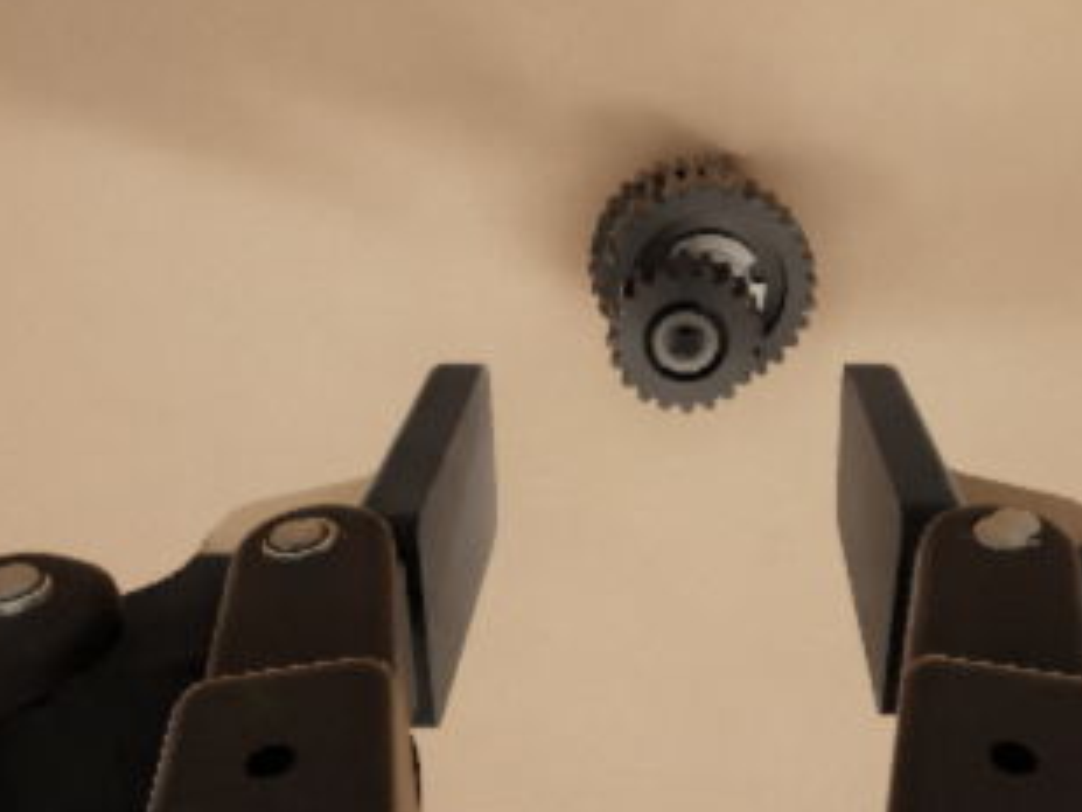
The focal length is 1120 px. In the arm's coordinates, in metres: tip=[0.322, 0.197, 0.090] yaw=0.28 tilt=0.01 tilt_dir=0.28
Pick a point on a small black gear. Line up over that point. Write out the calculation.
Small black gear: at (730, 337)
Where the gripper would land: (668, 352)
Gap right in the image ≈ 0.009 m
Gap up in the image ≈ 0.003 m
Image right, in the arm's axes = (cos(yaw), sin(yaw)) = (cos(0.28), sin(0.28)) = (0.961, 0.276)
Image up, in the arm's axes = (-sin(yaw), cos(yaw)) = (-0.276, 0.961)
Move = gap right · image right + gap up · image up = 0.009 · (0.961, 0.276) + 0.003 · (-0.276, 0.961) = (0.008, 0.005) m
Target = tip + move = (0.322, 0.197) + (0.008, 0.005) = (0.330, 0.202) m
Distance to move = √(0.008² + 0.005²) = 0.009 m
Already lined up (within 0.02 m)? 0.009 < 0.02, so yes
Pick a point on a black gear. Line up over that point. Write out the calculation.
Black gear: at (772, 232)
Where the gripper would land: (668, 352)
Gap right in the image ≈ 0.016 m
Gap up in the image ≈ 0.015 m
Image right, in the arm's axes = (cos(yaw), sin(yaw)) = (cos(0.28), sin(0.28)) = (0.961, 0.276)
Image up, in the arm's axes = (-sin(yaw), cos(yaw)) = (-0.276, 0.961)
Move = gap right · image right + gap up · image up = 0.016 · (0.961, 0.276) + 0.015 · (-0.276, 0.961) = (0.011, 0.019) m
Target = tip + move = (0.322, 0.197) + (0.011, 0.019) = (0.333, 0.216) m
Distance to move = √(0.011² + 0.019²) = 0.022 m
Already lined up (within 0.02 m)? 0.022 ≥ 0.02, so no
